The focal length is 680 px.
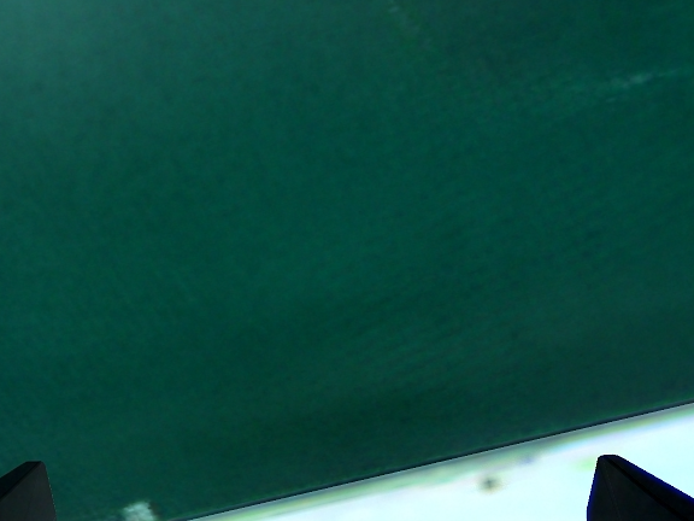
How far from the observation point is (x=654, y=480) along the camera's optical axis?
101 millimetres

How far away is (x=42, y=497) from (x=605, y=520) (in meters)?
0.09

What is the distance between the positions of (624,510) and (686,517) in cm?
1.6

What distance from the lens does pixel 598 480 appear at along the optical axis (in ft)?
0.37

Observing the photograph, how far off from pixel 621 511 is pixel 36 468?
0.09 meters

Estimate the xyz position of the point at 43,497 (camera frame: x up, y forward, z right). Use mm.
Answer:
(-38, 107, -49)

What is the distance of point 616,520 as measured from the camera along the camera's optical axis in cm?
10.6

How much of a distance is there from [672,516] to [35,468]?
91 mm

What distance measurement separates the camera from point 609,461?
10.9 cm

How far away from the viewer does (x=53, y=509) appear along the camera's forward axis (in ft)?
0.36

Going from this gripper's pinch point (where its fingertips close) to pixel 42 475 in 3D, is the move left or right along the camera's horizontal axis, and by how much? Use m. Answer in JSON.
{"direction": "left", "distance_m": 0.044}

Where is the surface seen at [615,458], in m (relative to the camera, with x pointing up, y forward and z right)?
(-0.031, 0.109, 0.042)

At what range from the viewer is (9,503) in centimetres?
9.4

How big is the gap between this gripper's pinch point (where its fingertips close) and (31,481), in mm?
46

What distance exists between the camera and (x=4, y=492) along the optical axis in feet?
0.31

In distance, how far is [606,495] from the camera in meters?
0.11

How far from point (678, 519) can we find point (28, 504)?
0.299 ft

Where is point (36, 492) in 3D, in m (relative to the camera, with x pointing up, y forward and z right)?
(-0.036, 0.104, -0.049)

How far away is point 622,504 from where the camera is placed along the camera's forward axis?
0.342ft

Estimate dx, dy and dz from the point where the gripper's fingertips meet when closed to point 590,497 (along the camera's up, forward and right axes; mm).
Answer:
(-2, 2, 45)
